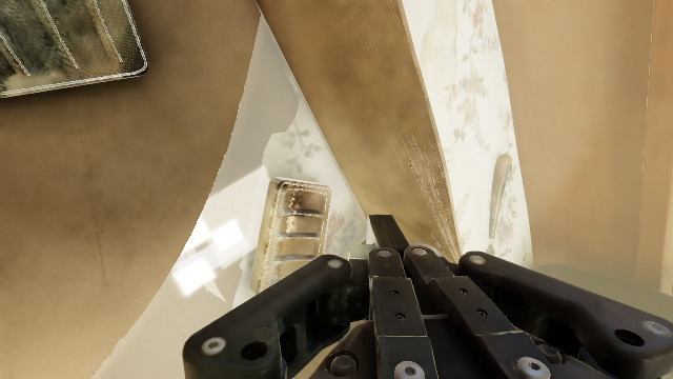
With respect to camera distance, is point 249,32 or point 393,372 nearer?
point 393,372

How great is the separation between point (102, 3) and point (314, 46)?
0.087m

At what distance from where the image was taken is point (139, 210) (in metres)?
0.174

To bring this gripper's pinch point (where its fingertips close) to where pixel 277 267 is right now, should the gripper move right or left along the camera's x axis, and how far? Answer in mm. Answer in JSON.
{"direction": "left", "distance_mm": 55}

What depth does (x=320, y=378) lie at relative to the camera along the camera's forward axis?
0.078 m

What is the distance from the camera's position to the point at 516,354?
7.7 centimetres

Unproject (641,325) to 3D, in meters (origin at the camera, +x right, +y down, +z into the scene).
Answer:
(0.078, 0.035, 0.091)

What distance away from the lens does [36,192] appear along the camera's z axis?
5.88 inches

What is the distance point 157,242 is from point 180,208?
2.0 cm

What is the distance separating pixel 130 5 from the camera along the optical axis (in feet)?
0.513

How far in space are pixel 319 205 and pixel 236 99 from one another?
0.257ft

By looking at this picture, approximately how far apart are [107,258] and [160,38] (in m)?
0.106

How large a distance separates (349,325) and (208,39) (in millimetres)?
149

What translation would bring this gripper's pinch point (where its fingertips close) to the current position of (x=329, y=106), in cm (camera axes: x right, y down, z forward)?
(-2.4, -6.8, 2.4)

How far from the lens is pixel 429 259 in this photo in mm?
123

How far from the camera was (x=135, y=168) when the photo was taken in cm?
17.0

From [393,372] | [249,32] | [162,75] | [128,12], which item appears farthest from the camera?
[249,32]

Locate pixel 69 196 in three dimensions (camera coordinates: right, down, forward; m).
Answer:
(-0.117, 0.003, 0.157)

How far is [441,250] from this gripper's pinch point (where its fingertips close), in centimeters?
4.1

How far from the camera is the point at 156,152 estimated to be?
17.4cm

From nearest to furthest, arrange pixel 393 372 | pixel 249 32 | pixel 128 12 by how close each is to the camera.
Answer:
pixel 393 372
pixel 128 12
pixel 249 32

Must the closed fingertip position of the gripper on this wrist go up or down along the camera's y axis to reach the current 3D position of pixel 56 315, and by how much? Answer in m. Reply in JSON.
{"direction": "down", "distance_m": 0.035}

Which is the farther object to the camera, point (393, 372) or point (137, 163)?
point (137, 163)

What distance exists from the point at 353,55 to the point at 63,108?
124 millimetres

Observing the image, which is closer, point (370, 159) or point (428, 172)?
point (428, 172)

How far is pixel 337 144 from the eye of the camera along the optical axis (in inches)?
8.56

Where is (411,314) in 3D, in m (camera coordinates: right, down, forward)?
(0.019, 0.031, 0.089)
